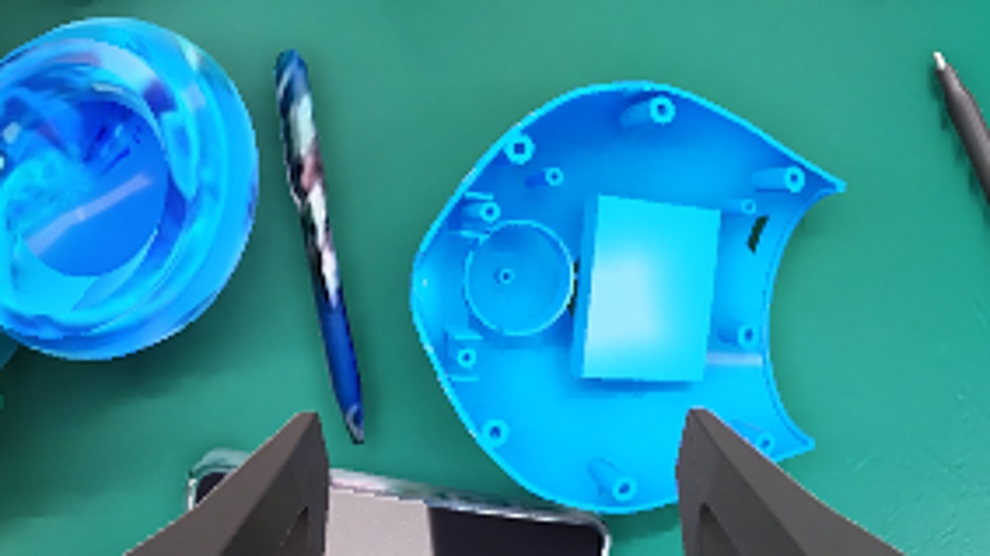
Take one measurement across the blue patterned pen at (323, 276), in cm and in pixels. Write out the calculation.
Physical span ≈ 14.0 cm
Edges: (286, 52), (351, 439)
Span in the image = √((351 - 286)² + (439 - 52)²) = 392 px
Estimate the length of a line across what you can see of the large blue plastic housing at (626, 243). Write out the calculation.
Physical span ≈ 13.7 cm
Edges: (595, 510), (646, 84)
Span in the image = √((646 - 595)² + (510 - 84)²) = 429 px
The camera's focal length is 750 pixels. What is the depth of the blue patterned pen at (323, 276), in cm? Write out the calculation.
Distance = focal length × physical span / span in the image = 750 × 14.0 / 392 = 26.8 cm
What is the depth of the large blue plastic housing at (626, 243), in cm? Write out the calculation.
Distance = focal length × physical span / span in the image = 750 × 13.7 / 429 = 24.0 cm
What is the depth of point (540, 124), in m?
0.227
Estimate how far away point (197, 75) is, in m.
0.199
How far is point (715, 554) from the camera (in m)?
0.101
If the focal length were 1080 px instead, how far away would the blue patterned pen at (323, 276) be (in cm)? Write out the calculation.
Distance = focal length × physical span / span in the image = 1080 × 14.0 / 392 = 38.6 cm
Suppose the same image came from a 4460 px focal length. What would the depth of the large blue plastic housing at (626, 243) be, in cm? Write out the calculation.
Distance = focal length × physical span / span in the image = 4460 × 13.7 / 429 = 142.4 cm
